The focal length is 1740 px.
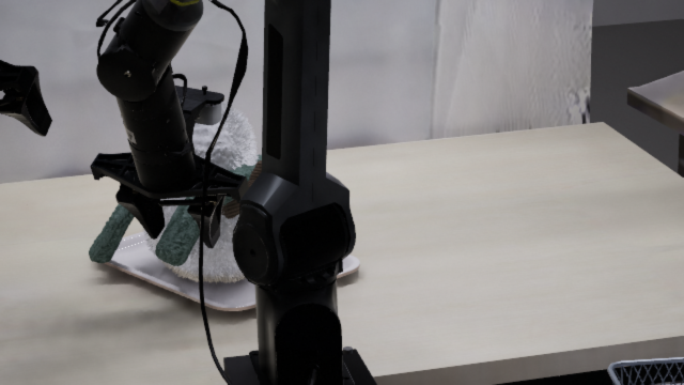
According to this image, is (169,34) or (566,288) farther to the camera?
(566,288)

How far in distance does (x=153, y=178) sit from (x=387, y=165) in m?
0.60

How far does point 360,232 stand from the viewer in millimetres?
2011

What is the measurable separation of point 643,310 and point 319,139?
0.47m

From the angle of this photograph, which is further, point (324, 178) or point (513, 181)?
point (513, 181)

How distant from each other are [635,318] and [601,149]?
56.8cm

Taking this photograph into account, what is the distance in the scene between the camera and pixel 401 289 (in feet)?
6.04

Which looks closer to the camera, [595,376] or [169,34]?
[169,34]

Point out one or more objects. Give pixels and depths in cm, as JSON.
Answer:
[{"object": "wire basket", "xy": [622, 365], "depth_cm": 161.0}]

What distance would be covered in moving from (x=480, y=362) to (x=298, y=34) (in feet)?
1.36

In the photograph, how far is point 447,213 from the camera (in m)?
2.06

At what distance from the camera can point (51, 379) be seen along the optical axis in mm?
1652

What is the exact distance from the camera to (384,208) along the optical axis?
209.0cm

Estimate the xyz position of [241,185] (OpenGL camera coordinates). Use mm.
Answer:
(-98, 7, -1695)

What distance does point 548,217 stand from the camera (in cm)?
204.1

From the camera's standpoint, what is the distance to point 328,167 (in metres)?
2.25

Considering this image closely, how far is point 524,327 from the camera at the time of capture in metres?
1.74

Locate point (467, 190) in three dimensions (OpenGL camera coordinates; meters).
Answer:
(0.155, 0.002, -2.141)
